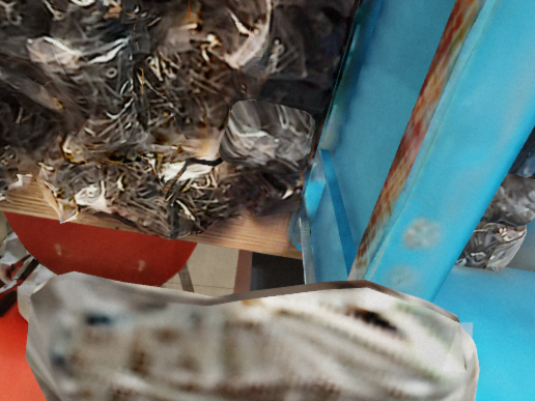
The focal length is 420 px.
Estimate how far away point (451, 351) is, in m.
0.068
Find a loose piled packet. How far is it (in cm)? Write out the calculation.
Pixel: (92, 141)
Edge pixels: (58, 123), (147, 134)
Size in the image = sqrt((147 - 58)**2 + (134 - 123)**2) = 90 px
True size ~ 7.1 cm
Depth = focal length * true size / size in the image = 420 * 7.1 / 90 = 33.1 cm
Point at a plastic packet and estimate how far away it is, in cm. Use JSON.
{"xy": [360, 351], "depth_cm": 6.7}
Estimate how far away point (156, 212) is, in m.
0.385
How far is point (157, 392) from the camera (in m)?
0.069
